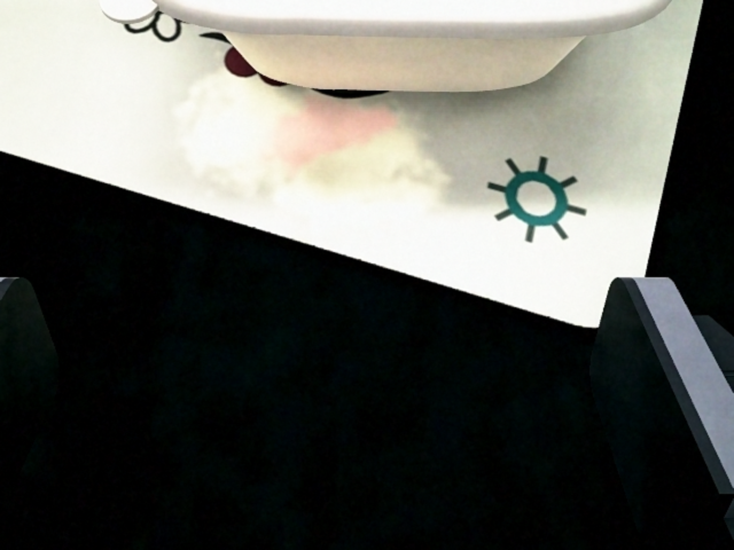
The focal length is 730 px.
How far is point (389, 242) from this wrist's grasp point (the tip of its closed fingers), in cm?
7.8

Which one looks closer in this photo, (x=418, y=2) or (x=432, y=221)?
(x=418, y=2)

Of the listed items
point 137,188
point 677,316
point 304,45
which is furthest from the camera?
point 137,188

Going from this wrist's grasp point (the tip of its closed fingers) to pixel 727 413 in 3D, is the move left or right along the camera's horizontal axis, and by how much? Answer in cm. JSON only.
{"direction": "right", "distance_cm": 4.6}

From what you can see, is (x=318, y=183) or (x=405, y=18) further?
(x=318, y=183)

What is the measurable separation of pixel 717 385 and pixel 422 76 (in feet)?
0.416

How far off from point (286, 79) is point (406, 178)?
42 mm

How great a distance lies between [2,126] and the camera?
202mm

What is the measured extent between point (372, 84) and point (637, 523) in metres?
0.136

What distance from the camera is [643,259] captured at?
0.183 meters

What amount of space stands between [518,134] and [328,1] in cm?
7.0

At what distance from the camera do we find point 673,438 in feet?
0.267

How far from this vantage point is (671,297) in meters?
0.095

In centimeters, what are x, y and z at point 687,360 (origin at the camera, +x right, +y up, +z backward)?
(3.8, -1.0, -8.5)

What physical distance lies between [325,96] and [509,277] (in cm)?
7.3

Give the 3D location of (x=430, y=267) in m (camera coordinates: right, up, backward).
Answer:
(0.016, 0.002, -0.183)

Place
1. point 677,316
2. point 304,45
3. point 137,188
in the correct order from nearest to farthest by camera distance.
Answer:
1. point 677,316
2. point 304,45
3. point 137,188

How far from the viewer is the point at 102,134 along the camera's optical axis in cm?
20.0

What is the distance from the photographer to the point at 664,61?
20.7 centimetres

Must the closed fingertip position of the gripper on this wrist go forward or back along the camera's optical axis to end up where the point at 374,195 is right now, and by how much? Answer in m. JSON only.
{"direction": "forward", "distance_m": 0.081}

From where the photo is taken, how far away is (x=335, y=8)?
0.498 ft

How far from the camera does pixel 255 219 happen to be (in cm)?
18.9

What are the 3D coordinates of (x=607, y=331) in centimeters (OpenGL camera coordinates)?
(3.4, -0.8, -10.4)

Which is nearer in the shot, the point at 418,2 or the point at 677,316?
the point at 677,316

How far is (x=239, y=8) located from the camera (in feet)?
0.499

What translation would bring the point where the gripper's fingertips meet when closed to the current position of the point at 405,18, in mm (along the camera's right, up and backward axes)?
(14, 58, -41)

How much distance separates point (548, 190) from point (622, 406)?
0.103m
